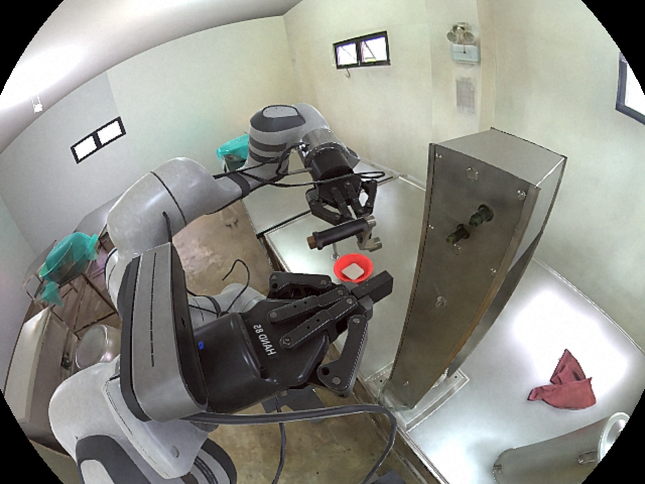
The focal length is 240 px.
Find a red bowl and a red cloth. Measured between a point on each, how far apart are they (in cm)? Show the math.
Red bowl: pixel (368, 265), depth ≈ 109.8 cm
Red cloth: pixel (549, 395), depth ≈ 46.8 cm
Difference in the image plane ≈ 74.3 cm
Depth difference = 109.8 − 46.8 = 63.0 cm
Straight-line distance = √(difference in the image plane² + depth difference²) = √(74.3² + 63.0²) = 97.4 cm
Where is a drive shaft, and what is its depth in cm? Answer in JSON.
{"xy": [455, 236], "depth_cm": 23.0}
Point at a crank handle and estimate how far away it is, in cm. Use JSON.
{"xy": [347, 230], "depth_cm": 30.4}
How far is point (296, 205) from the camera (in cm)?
168.4
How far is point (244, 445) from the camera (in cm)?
113.3
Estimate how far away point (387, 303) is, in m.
0.97
